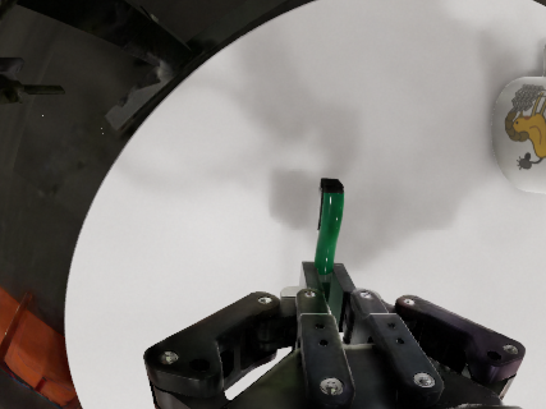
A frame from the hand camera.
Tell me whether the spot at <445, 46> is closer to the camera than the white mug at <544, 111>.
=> no
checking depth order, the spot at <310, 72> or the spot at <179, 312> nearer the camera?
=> the spot at <310, 72>
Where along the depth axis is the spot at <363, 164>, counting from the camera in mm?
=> 203 millimetres
